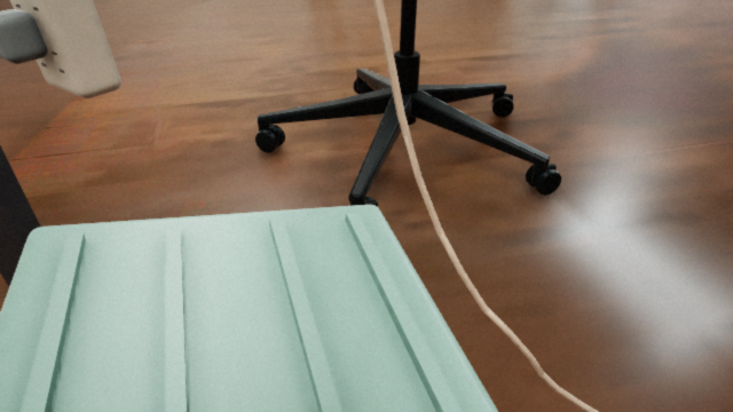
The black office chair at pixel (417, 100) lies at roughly 1065 mm from the camera.
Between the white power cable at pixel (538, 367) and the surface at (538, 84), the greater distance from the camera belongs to the surface at (538, 84).
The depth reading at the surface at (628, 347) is 697 mm.
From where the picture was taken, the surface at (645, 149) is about 1172 mm away.
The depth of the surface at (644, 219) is 945 mm.
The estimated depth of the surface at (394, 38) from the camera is 1923 mm.
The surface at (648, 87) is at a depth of 1489 mm.
